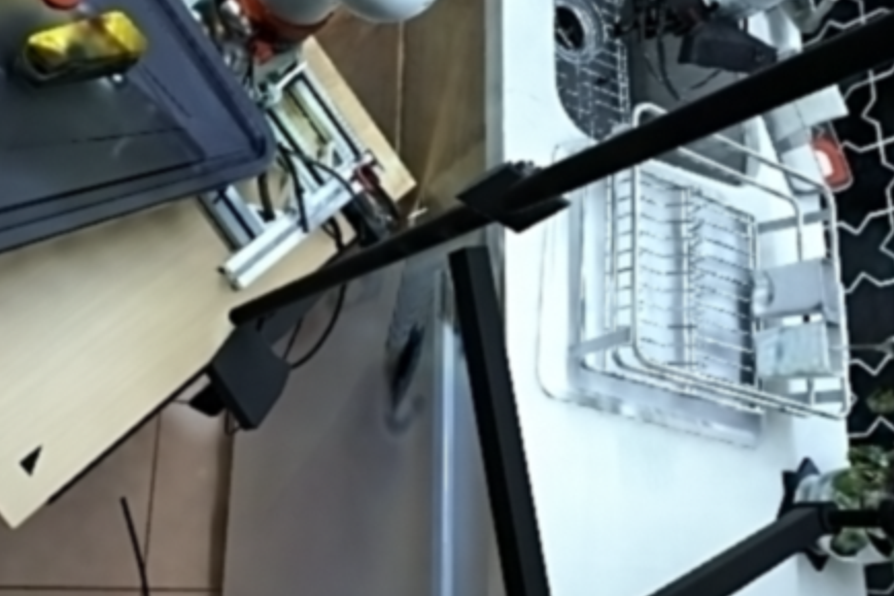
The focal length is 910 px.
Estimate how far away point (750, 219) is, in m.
1.300
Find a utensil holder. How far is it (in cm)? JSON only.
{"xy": [810, 277], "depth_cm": 117.4}
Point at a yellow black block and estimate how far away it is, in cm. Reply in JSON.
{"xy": [81, 56], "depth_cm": 80.9}
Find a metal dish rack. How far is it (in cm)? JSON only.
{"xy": [802, 407], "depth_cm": 108.7}
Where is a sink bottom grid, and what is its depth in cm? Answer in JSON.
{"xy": [586, 73], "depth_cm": 159.7}
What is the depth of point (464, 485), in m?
1.096
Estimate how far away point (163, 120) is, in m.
0.901
